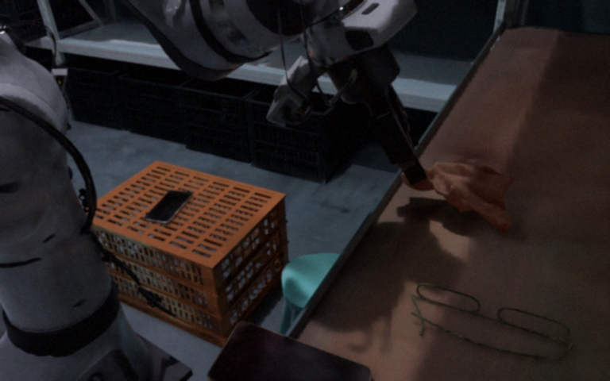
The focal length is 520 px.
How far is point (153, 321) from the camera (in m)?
1.432
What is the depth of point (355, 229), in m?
1.747
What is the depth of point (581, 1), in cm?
181.0
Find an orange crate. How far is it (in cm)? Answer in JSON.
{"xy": [214, 271], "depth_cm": 120.3}
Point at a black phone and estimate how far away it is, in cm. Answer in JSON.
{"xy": [167, 207], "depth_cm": 138.4}
